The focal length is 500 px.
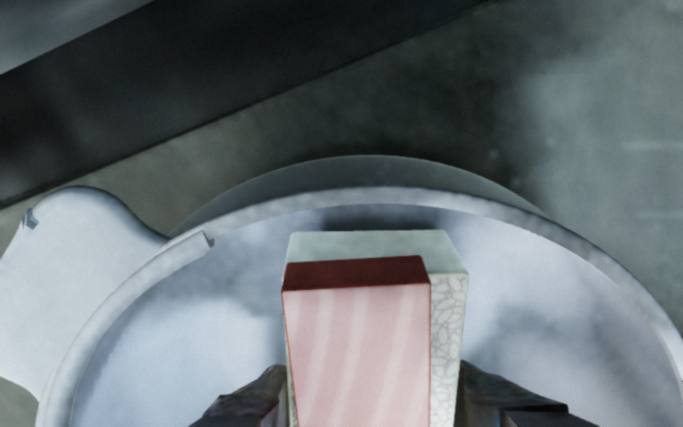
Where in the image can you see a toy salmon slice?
(378, 307)

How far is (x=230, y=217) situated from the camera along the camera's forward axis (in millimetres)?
70

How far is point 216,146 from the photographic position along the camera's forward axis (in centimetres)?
12.0

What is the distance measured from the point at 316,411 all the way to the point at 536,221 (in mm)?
52

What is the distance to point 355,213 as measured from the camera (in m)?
0.123

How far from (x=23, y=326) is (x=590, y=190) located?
0.125 metres

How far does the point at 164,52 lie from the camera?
4.50 inches

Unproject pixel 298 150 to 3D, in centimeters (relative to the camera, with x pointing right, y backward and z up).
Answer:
(-1.0, -12.1, 1.5)

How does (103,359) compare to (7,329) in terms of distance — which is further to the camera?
(103,359)

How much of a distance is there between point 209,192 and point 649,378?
103 millimetres

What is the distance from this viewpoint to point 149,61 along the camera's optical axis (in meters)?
0.115

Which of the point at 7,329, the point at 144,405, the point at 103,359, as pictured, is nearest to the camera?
the point at 7,329

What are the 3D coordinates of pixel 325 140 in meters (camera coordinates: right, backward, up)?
(-0.004, -0.120, 0.018)

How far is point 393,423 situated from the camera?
0.092m

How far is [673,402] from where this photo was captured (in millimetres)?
88

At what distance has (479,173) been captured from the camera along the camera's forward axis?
124 mm

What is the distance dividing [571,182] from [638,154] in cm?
1.7
